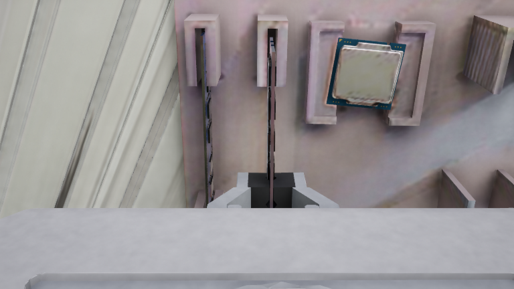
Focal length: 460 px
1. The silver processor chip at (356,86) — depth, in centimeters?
25.1 cm.
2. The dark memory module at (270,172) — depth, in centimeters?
19.8 cm.
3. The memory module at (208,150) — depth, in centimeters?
25.7 cm.
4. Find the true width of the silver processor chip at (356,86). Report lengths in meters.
0.036 m.
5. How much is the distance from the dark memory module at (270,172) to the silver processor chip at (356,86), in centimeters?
8.4 cm.
